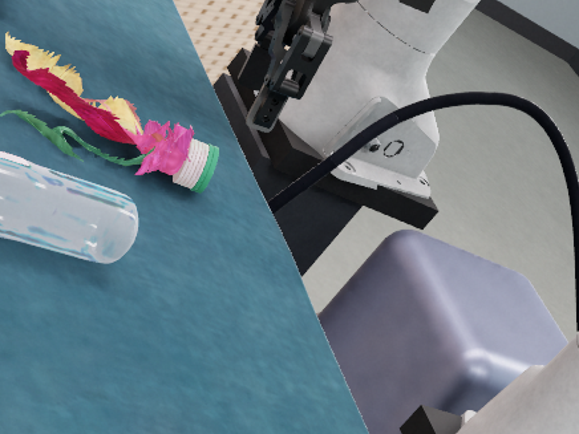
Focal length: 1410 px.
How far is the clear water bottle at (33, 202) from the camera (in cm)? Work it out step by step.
True size ≈ 5.2 cm
Edges: (22, 242), (43, 167)
Size in the image = √((43 - 22)² + (242 - 167)²) = 78 px
Depth = focal length · true size / size in the image = 1410 · 5.2 / 78 = 94.0 cm
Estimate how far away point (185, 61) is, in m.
1.391
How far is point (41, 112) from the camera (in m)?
1.113
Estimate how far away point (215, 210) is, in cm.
118.2
